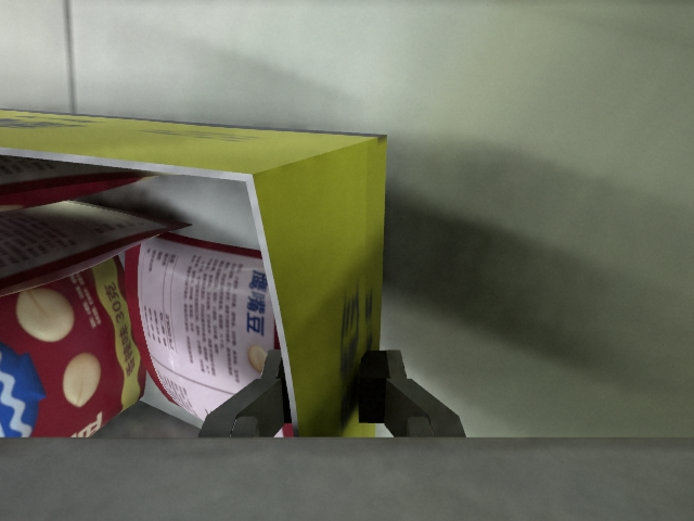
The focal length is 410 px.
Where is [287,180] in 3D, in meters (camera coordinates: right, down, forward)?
(-0.011, -0.015, 0.078)

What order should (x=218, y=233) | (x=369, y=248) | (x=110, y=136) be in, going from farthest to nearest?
(x=218, y=233) > (x=369, y=248) > (x=110, y=136)

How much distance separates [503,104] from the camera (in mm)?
141

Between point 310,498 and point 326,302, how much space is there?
4.3 cm

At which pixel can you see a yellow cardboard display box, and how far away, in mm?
(336, 202), 99 mm

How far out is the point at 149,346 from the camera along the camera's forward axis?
19.3 centimetres

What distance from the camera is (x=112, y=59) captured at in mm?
218

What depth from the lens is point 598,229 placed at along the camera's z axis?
0.459 ft

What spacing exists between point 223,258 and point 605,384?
0.153 m

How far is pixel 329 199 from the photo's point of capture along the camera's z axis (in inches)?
3.73

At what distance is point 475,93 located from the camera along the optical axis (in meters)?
0.143

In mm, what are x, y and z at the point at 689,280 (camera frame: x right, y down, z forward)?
(109, 6, 133)

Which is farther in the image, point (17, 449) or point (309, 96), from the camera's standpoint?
point (309, 96)

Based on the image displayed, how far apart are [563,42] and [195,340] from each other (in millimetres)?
169

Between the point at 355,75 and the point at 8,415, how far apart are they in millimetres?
188

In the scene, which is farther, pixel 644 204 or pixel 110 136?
pixel 644 204

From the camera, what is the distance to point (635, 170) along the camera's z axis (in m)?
0.130

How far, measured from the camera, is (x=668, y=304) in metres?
0.138
